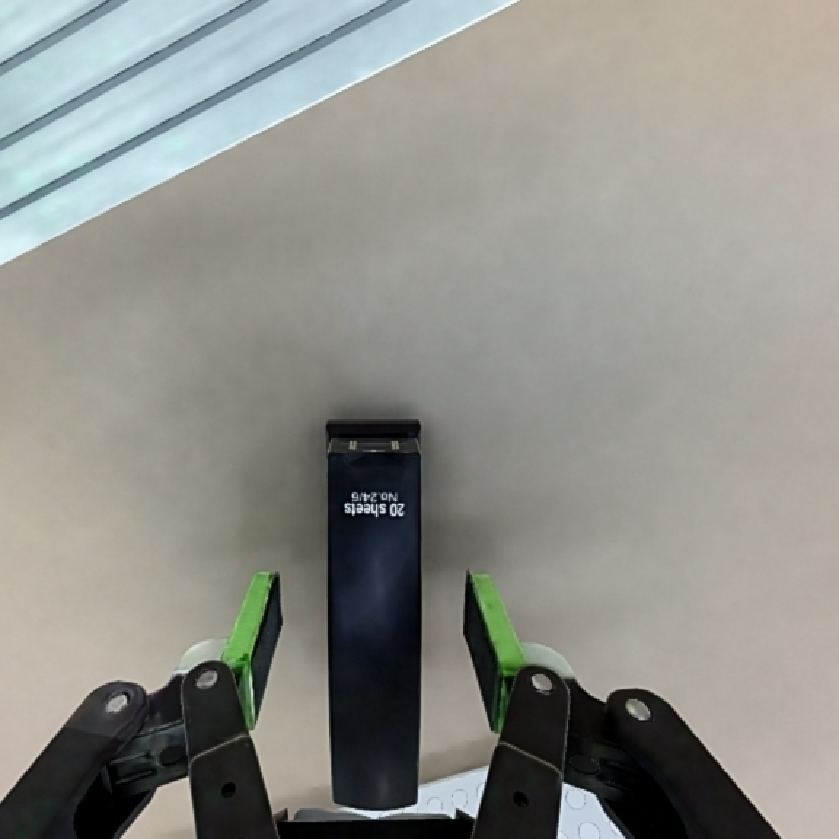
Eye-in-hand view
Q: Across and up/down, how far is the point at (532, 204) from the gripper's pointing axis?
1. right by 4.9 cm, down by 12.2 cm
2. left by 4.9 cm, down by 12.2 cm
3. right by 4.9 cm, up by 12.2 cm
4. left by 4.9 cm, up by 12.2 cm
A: 3.
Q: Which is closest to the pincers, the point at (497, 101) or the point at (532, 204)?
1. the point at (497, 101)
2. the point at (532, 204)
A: 2.
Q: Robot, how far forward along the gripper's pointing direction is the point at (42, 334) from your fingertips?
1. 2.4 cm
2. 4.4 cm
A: 1.
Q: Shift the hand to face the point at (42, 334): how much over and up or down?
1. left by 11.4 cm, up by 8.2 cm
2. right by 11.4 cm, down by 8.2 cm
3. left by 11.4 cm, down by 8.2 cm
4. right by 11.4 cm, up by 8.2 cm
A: 1.
